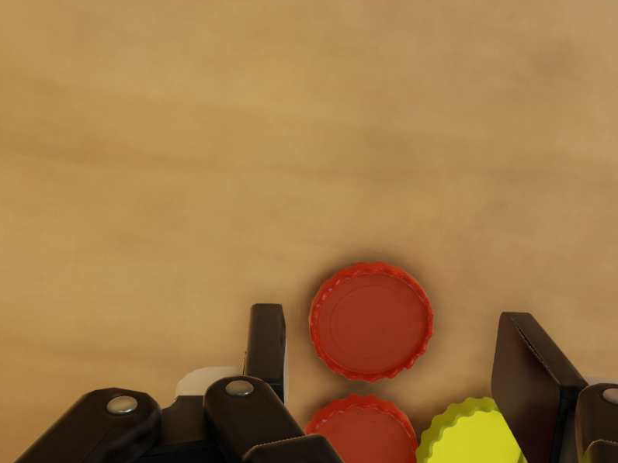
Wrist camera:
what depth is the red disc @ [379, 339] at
18.9cm, roughly.
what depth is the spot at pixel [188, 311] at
18.8cm, roughly.
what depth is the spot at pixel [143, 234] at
18.1cm, roughly.
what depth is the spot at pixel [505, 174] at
18.3cm, roughly.
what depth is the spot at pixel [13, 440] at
19.6cm, roughly.
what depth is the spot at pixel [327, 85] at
17.3cm, roughly.
